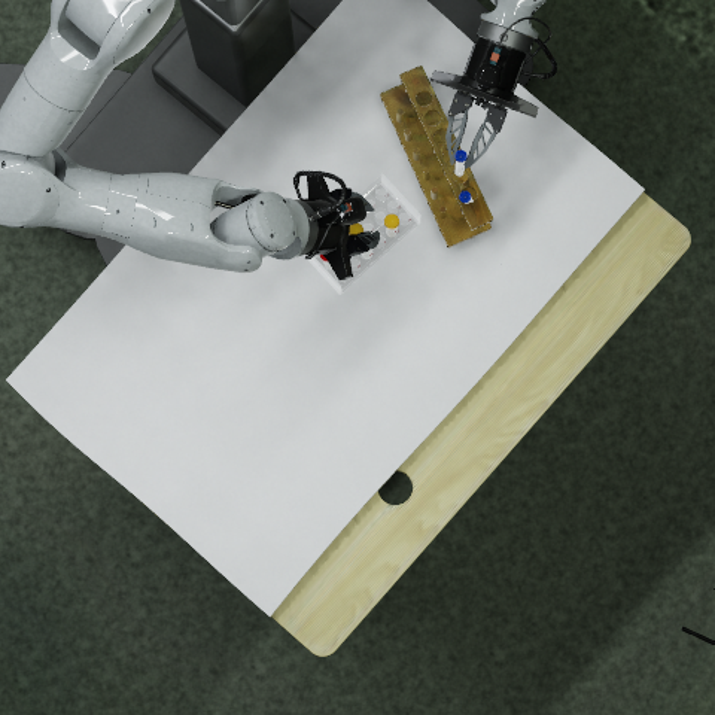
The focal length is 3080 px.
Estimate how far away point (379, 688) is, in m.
4.862
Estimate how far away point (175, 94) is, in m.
4.892
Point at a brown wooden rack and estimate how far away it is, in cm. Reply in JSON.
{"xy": [432, 155], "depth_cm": 434.0}
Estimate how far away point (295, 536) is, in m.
4.297
